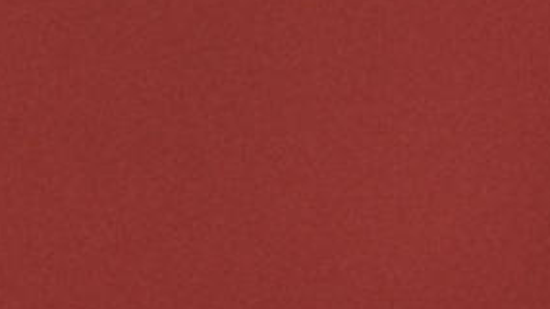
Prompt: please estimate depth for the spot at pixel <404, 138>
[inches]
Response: From the viewpoint of this photo, the spot at pixel <404, 138> is 16.6 inches away.

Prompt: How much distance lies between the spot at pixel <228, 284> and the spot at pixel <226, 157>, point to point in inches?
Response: Measured point to point, the spot at pixel <228, 284> and the spot at pixel <226, 157> are 0.9 inches apart.

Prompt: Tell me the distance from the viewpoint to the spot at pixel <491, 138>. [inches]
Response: The spot at pixel <491, 138> has a depth from the camera of 16.6 inches.

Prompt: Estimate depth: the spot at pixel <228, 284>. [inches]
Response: The picture puts the spot at pixel <228, 284> at a depth of 15.8 inches.

